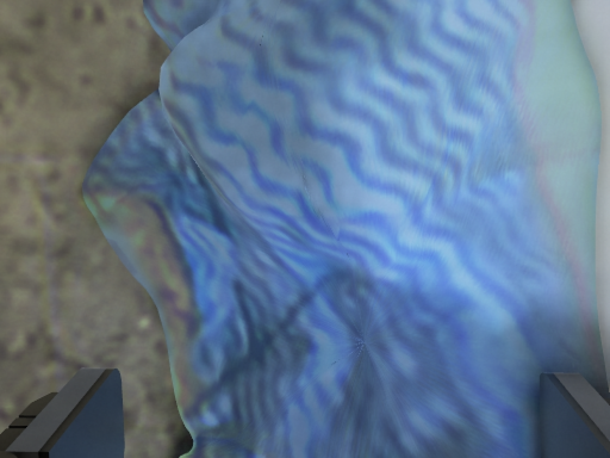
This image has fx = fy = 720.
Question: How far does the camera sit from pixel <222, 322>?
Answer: 7.4 inches

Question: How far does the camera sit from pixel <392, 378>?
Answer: 6.1 inches

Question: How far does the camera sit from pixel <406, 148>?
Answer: 5.1 inches

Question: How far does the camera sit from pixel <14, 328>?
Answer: 7.0 inches

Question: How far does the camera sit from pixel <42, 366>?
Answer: 7.1 inches

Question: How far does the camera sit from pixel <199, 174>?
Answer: 6.8 inches

